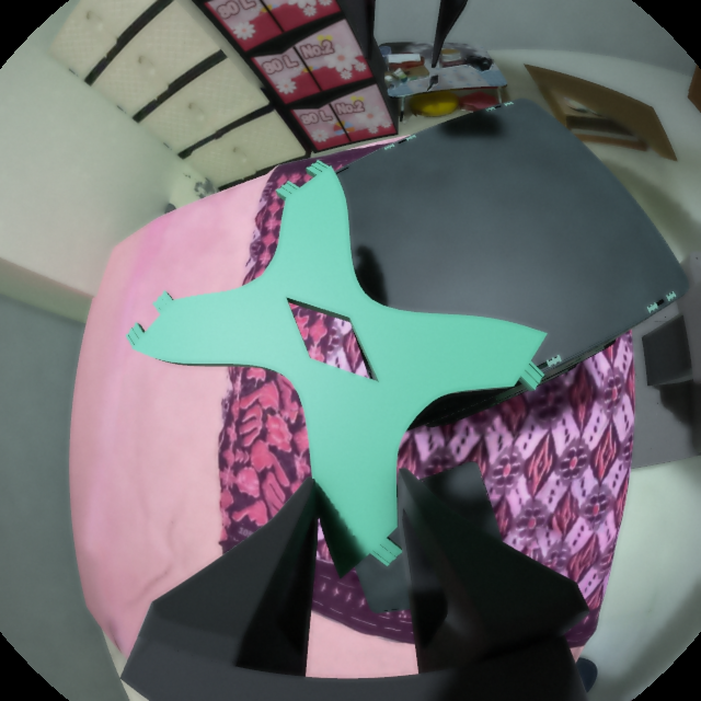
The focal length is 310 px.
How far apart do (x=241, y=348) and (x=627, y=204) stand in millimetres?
248

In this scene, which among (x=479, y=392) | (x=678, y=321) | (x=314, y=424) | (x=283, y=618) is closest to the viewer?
(x=283, y=618)

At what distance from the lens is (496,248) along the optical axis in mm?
164

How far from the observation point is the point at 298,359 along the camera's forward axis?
0.11 m

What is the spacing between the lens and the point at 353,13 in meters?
0.13

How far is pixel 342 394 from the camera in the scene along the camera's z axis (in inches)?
4.24

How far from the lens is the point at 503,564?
4.3 centimetres

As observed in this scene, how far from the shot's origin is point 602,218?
5.47 inches

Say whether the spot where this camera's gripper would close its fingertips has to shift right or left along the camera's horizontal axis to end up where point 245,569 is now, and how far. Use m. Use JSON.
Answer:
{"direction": "left", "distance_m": 0.023}

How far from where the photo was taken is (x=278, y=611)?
0.227ft

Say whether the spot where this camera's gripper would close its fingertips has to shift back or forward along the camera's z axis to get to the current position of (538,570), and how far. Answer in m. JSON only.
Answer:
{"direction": "back", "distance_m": 0.068}

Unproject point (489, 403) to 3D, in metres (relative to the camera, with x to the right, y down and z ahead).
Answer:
(0.130, 0.050, 0.268)

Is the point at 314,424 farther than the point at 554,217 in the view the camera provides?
No

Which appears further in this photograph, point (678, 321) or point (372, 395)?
point (678, 321)

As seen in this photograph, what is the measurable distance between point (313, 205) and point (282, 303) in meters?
0.05

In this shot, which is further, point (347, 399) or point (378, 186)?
point (378, 186)

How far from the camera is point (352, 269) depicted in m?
0.12

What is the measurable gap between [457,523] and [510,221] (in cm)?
17.5

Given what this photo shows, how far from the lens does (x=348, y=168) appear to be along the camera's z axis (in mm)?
222

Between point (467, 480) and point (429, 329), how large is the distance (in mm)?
345

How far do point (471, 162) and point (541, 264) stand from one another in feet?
0.31

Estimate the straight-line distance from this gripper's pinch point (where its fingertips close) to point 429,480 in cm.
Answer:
33.4

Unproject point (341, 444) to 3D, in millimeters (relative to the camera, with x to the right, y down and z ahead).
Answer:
(-3, 32, 104)

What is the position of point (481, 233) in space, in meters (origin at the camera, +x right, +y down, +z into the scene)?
(0.080, -0.072, 0.169)

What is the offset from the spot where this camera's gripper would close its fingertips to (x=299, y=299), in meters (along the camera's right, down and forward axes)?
(-0.022, -0.069, 0.011)

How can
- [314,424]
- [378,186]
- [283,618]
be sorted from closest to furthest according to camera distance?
[283,618] < [314,424] < [378,186]
